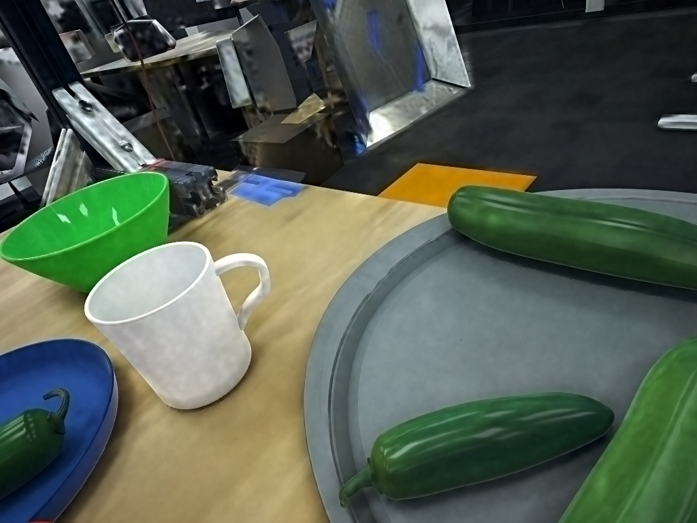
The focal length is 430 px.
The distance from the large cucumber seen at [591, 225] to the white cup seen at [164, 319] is 247 mm.
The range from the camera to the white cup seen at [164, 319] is 222 mm.
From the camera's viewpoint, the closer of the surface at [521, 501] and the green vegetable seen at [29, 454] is the surface at [521, 501].
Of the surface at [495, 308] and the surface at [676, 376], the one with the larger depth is the surface at [495, 308].
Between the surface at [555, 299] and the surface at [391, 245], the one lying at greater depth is the surface at [391, 245].
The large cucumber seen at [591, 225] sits 254 mm from the camera.
